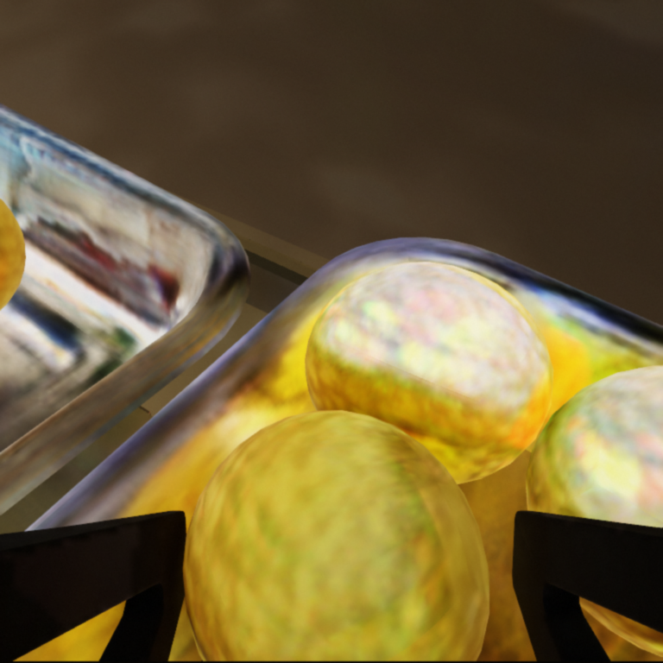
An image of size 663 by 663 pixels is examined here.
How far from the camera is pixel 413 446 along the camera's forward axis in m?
0.10

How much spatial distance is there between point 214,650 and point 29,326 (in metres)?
0.14

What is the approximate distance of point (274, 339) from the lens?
140mm

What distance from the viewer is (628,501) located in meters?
0.10

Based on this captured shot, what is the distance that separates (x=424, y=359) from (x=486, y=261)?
58mm

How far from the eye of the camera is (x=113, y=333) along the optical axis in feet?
0.61

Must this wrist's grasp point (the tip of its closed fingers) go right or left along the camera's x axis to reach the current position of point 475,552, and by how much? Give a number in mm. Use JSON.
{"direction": "right", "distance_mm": 20}

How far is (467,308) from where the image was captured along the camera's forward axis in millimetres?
119

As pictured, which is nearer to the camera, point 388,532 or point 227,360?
point 388,532

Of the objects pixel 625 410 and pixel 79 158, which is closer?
pixel 625 410

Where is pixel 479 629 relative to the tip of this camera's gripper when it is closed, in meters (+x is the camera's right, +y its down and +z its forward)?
(0.020, 0.007, -0.015)

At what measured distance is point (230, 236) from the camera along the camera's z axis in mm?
160

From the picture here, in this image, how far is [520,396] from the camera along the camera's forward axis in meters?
0.12

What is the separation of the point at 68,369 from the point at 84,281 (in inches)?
1.27

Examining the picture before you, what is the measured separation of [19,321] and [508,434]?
160 mm

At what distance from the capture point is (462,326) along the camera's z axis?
11.6 cm

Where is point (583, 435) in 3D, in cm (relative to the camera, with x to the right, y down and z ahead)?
(4.6, 1.9, 10.6)

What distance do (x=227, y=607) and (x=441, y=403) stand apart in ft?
0.18

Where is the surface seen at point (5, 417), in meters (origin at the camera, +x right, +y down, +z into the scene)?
(-0.093, 0.025, 0.165)

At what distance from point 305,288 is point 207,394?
0.04 meters

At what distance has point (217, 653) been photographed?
8.6 centimetres

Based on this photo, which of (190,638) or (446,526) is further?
(190,638)

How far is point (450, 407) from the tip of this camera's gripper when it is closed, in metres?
0.03

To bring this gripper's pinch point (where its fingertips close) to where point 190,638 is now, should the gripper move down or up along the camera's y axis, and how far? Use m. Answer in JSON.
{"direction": "down", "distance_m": 0.027}

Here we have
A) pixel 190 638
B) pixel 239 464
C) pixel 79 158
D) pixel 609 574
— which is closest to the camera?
pixel 609 574

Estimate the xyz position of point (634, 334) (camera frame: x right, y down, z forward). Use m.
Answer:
(0.074, 0.001, 0.140)

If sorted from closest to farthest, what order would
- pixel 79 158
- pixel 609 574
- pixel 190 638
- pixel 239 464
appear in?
1. pixel 609 574
2. pixel 239 464
3. pixel 190 638
4. pixel 79 158
